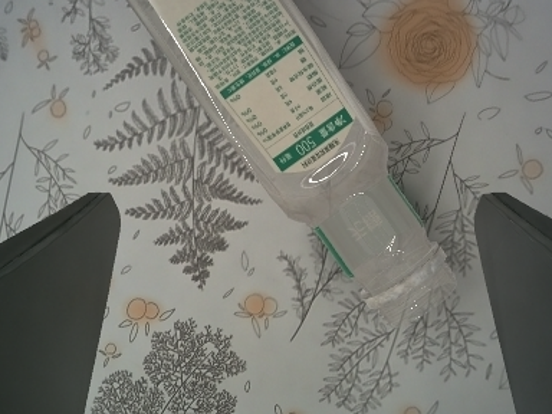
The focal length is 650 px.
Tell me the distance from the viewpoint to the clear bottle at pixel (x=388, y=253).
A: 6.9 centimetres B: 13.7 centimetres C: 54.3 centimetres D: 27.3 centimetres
D
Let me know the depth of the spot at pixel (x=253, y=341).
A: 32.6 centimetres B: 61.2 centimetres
A
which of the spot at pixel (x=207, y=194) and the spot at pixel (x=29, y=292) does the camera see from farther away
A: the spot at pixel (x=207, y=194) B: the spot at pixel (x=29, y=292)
A
